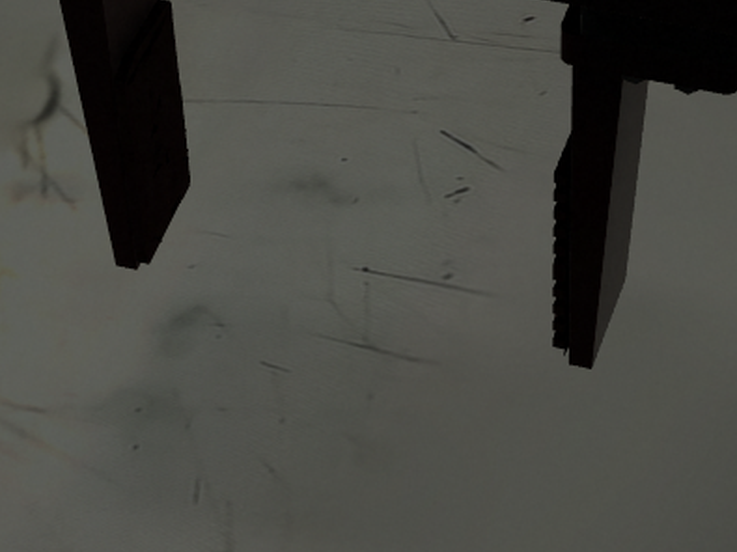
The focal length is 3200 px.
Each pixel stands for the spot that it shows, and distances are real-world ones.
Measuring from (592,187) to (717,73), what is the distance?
4.2 cm

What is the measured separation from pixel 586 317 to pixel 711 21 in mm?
82

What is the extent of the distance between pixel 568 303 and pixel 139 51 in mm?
81

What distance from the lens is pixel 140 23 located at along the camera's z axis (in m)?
0.522

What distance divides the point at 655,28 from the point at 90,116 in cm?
10.8

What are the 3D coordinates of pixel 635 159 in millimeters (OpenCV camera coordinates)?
(43, -19, 515)

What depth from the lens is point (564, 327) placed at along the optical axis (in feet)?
1.716

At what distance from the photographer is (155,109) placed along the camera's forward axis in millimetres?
530

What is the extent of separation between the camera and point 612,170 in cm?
49.3

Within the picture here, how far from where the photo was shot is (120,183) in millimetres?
531

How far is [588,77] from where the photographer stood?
18.89 inches

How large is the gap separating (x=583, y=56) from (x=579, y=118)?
0.022 meters

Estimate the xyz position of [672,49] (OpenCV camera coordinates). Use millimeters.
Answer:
(44, -33, 460)

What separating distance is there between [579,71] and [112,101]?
0.082 meters

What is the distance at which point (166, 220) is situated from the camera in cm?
54.9

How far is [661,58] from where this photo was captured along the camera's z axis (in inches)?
18.18

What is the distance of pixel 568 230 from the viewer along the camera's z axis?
0.509 m

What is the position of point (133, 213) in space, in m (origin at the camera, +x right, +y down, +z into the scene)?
(-0.040, -0.011, 0.536)
